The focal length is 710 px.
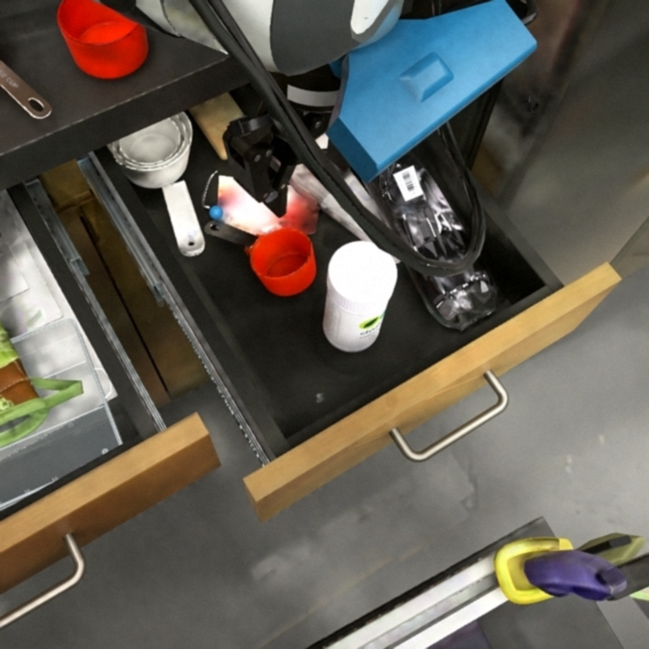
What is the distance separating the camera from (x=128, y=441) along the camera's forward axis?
52.8 cm

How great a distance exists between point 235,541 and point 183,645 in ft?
0.601

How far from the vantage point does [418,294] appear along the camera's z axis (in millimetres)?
660

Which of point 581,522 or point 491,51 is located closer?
point 491,51

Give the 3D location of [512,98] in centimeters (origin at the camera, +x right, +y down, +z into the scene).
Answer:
(16.0, -19.3, 60.9)

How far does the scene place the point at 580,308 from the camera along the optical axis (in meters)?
0.582

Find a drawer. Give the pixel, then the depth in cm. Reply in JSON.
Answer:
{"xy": [72, 500], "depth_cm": 48.9}

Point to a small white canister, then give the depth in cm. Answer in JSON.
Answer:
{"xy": [340, 324], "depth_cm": 58.3}

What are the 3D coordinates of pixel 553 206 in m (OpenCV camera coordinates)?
(0.249, -0.128, 0.775)

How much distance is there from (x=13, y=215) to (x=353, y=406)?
377 mm

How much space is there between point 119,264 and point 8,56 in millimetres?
270

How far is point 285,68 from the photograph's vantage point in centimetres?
27.5

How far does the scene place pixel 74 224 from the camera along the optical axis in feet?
2.314

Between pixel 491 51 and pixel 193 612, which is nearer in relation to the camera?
pixel 491 51

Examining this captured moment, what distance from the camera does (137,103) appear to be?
578 mm

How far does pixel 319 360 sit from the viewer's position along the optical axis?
0.630 metres

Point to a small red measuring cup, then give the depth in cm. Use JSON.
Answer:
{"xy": [281, 273], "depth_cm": 65.2}

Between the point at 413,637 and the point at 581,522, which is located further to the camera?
the point at 581,522

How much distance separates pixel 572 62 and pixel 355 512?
927 mm

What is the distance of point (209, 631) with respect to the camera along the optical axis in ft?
3.914
